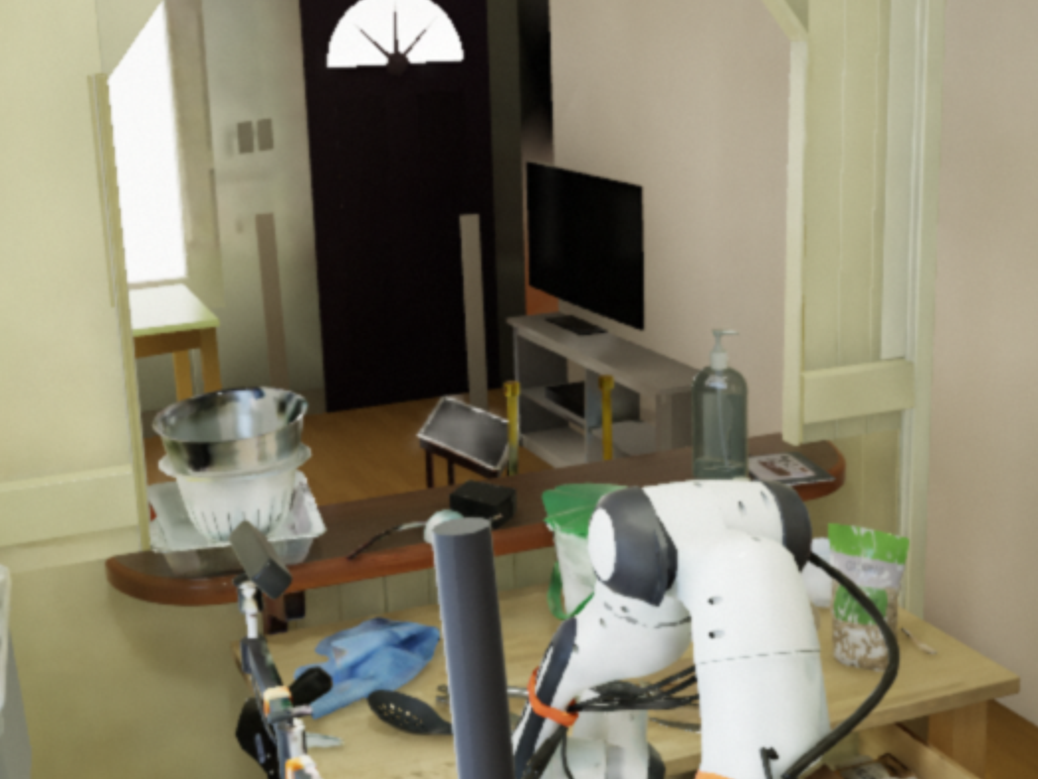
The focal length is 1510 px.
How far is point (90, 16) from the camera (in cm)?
223.5
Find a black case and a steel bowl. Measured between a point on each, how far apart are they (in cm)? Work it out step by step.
Black case: at (488, 498), depth ≈ 250.3 cm
Steel bowl: at (189, 435), depth ≈ 247.8 cm
Difference across the image ≈ 50.4 cm
Depth difference = 250.3 - 247.8 = 2.5 cm
Distance = √(difference across the image² + depth difference²) = √(50.4² + 2.5²) = 50.5 cm
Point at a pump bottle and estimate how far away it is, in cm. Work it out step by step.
Position in the image: (718, 381)
Opposite edges: (691, 404), (746, 404)
Apparent size = 746 - 691 = 55 px
True size ≈ 9.6 cm
Distance from the camera = focal length × true size / apparent size = 1510 × 9.6 / 55 = 263.6 cm
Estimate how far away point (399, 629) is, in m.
2.392
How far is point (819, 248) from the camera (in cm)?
278.6
